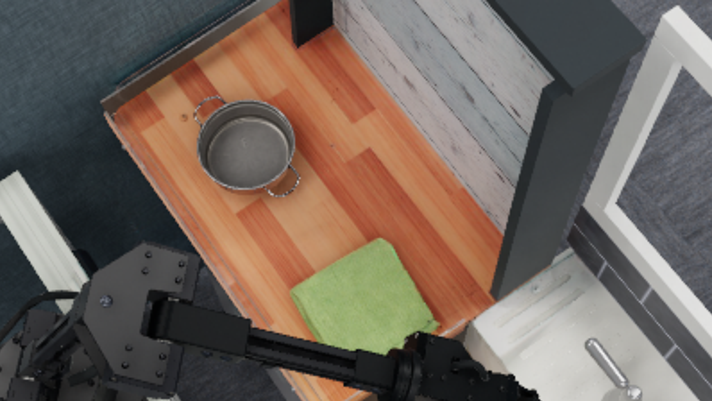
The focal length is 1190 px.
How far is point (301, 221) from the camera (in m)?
1.192
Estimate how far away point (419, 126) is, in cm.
120.2
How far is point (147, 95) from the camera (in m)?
1.256
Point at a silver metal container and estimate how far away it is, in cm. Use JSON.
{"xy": [263, 154], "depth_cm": 121.9}
